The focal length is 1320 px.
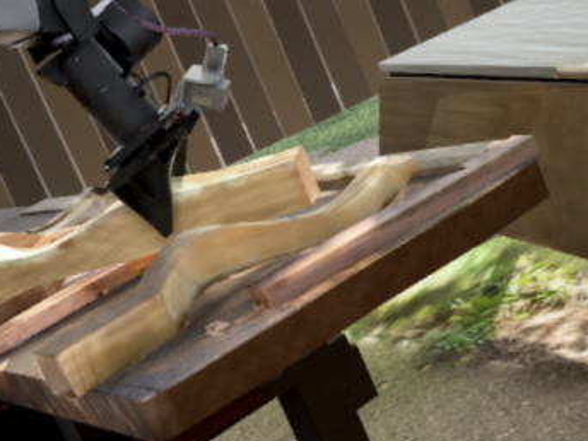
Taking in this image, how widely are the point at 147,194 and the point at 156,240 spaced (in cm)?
5.7

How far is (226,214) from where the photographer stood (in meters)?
1.40

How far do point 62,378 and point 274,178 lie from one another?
1.069 feet

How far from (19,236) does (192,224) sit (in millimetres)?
402

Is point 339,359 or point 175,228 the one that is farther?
point 339,359

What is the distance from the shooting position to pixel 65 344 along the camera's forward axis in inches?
46.69

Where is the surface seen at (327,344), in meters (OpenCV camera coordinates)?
(0.045, 0.167, 1.785)

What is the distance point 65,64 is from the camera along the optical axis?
135.3cm

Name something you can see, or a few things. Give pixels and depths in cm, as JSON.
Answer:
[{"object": "reddish wooden plank", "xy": [26, 323], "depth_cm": 147.4}, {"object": "light wood curved leg", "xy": [258, 243], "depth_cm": 129.3}, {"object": "large leg blank", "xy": [118, 223], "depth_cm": 140.7}, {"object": "wooden strip", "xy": [414, 212], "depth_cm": 125.6}]

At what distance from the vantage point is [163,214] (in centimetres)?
138.8

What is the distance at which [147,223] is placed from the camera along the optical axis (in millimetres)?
1398

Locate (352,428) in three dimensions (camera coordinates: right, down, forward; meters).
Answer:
(0.080, 0.283, 1.802)

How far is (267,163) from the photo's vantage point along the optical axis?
1386mm

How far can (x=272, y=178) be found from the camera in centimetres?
137.3

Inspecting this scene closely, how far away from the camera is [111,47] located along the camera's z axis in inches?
54.82

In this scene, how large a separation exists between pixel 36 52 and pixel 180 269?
0.30 meters

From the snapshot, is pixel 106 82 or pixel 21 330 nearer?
pixel 106 82
